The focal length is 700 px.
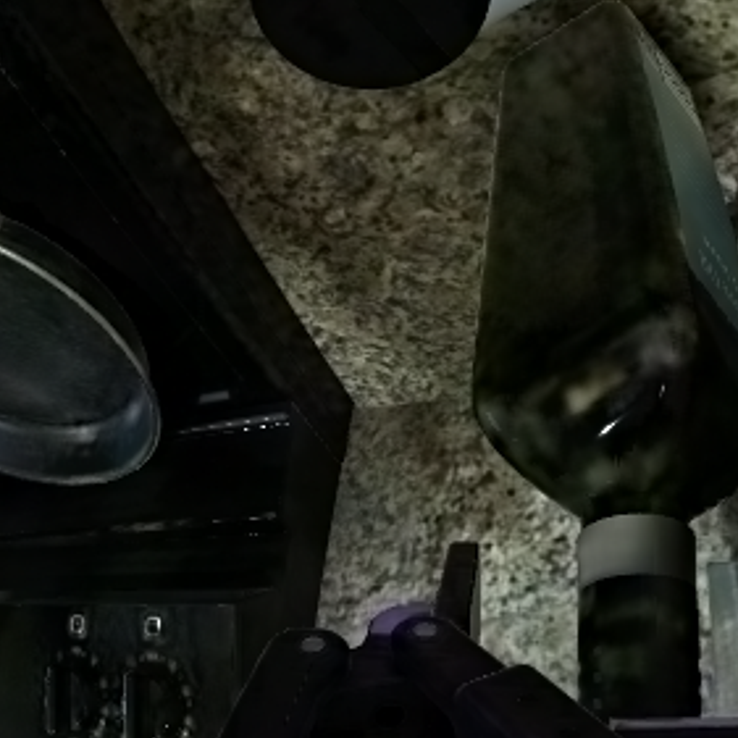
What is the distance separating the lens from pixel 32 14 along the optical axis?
282 mm

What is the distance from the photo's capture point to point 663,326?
0.154 m

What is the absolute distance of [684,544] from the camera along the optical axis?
0.151 metres

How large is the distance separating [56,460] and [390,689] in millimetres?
488

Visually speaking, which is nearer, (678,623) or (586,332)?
(678,623)

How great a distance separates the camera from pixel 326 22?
15.9cm

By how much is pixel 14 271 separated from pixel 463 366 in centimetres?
32.1

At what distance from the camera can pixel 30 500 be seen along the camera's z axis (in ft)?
1.850

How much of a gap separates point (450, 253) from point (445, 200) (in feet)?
0.137

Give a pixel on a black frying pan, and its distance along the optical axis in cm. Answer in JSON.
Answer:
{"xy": [45, 395], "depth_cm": 49.5}

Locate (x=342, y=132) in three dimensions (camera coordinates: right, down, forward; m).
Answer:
(-0.018, -0.132, 0.378)

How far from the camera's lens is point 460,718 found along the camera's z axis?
0.284 feet

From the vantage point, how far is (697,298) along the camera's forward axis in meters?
0.162

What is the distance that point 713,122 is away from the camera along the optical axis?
323 mm

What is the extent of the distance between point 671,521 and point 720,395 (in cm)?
3.5

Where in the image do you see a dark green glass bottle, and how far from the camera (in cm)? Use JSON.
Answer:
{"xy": [642, 248], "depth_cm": 17.1}

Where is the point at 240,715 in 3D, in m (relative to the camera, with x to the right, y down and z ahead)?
(-0.020, 0.047, 0.088)
